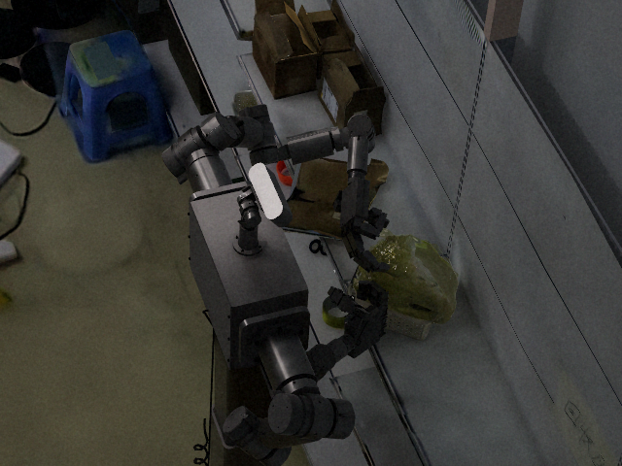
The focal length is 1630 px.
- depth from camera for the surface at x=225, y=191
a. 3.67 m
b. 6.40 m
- a
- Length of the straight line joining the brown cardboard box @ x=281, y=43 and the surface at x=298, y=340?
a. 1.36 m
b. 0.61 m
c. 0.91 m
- a
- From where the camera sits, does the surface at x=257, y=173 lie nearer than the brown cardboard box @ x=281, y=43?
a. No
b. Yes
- b
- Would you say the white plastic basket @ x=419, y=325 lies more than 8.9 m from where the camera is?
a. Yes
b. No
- b
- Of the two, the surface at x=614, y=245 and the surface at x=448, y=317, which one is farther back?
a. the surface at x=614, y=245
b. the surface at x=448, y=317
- b
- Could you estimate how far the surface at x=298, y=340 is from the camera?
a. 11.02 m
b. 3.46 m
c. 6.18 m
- b
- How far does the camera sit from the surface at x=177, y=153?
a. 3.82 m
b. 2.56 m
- a
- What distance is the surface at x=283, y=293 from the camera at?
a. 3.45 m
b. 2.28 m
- a
